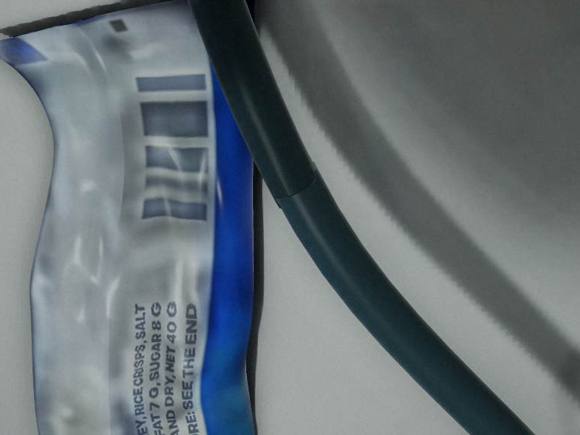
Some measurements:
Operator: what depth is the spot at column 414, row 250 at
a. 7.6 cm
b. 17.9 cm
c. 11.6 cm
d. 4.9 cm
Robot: b.
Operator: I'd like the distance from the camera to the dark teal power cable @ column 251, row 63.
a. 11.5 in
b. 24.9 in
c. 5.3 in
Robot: c.
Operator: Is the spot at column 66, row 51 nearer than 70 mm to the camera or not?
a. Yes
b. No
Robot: b.
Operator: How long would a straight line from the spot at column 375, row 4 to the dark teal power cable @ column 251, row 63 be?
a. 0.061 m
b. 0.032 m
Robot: b.
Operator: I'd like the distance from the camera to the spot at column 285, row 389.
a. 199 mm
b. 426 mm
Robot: a.
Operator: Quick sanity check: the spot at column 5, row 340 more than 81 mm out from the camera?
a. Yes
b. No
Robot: a.
